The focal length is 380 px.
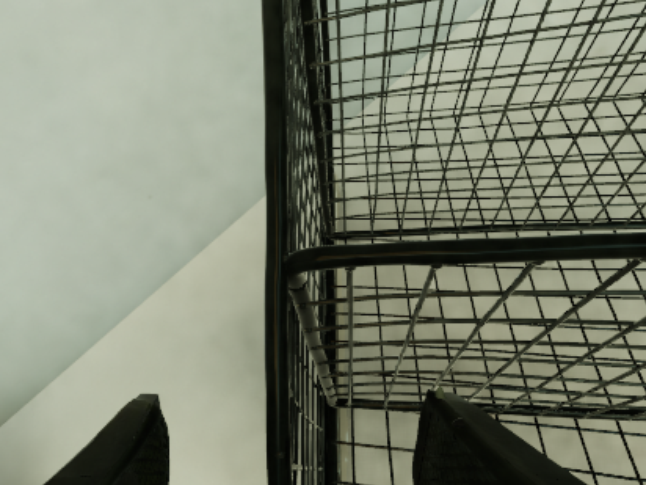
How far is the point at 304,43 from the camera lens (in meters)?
0.105

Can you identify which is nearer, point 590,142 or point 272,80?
point 272,80

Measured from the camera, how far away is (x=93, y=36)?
126mm

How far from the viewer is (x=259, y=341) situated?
210 mm

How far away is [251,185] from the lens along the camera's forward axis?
0.815ft

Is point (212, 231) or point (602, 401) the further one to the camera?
point (212, 231)

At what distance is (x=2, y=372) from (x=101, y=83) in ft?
0.513

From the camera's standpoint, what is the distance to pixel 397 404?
145 mm

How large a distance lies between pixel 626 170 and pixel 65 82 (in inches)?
11.87

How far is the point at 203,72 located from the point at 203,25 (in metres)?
0.020

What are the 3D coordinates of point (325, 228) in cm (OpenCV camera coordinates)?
(-0.1, -0.7, 18.1)

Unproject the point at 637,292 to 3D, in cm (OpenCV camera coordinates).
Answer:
(4.9, 0.8, 7.0)

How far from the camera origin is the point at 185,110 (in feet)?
0.575

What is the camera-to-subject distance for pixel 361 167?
0.897 ft

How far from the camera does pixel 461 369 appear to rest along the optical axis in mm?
200

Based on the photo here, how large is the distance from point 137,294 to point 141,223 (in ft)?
0.175

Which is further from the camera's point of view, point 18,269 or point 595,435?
point 595,435
